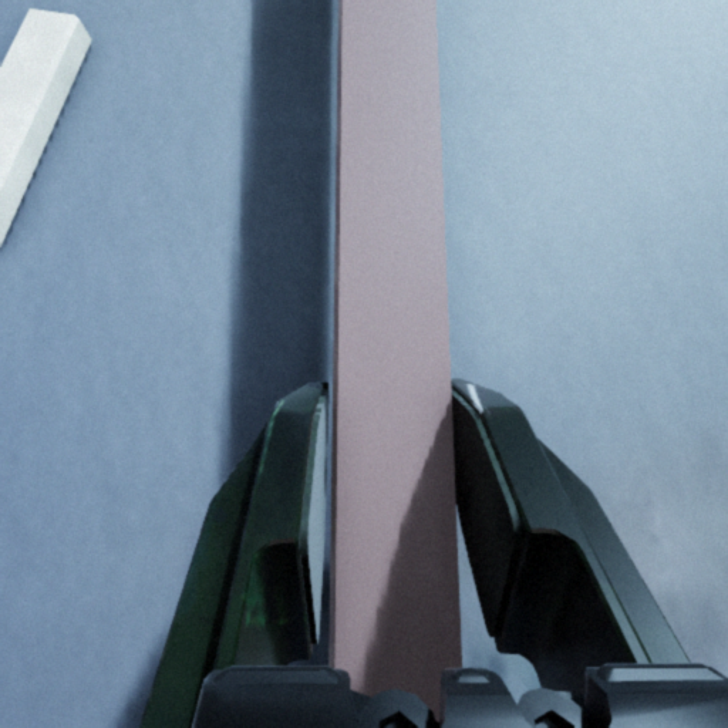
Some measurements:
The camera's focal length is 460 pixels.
Query: Taking depth into account, what's the distance between pixel x=84, y=241 and the dusty-pink strip at x=391, y=528, in m?
Result: 0.146m
Query: How far is the dusty-pink strip at x=391, y=528 from where the picture was taken, in m?
Result: 0.088m
Query: depth of pixel x=683, y=445
[m]
Result: 0.141m
Query: Tell me the distance between pixel x=504, y=647 and pixel x=683, y=445. [m]
Result: 0.106m
Query: From where the camera is, is pixel x=292, y=113 the more distant one compared to pixel x=415, y=253?
Result: yes
Query: Q: distance between pixel x=19, y=246 and pixel x=420, y=509, in m?
Result: 0.164m
Query: Tell me the distance between pixel x=415, y=253 and pixel x=292, y=113. [m]
Result: 0.108m
Query: Is pixel x=504, y=647 farther from the camera than pixel x=19, y=246?
Result: no
